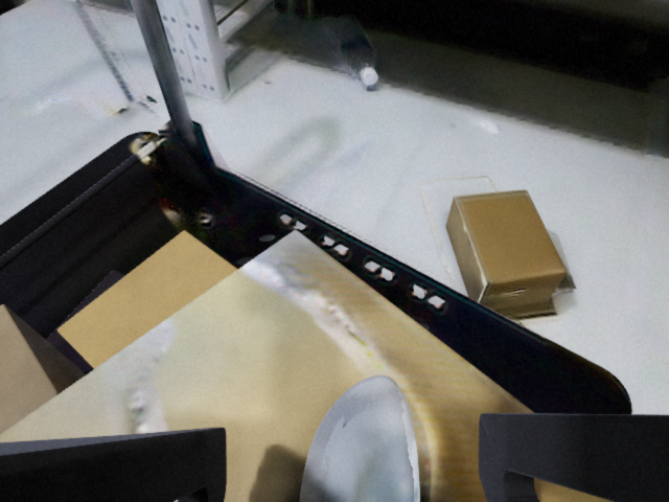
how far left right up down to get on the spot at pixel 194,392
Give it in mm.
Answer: Left 43 millimetres / up 3 millimetres.
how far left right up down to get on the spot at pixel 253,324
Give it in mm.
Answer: Left 29 millimetres / up 20 millimetres.
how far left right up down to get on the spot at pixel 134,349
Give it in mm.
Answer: Left 64 millimetres / up 13 millimetres.
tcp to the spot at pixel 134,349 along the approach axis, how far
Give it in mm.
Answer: 36 millimetres.
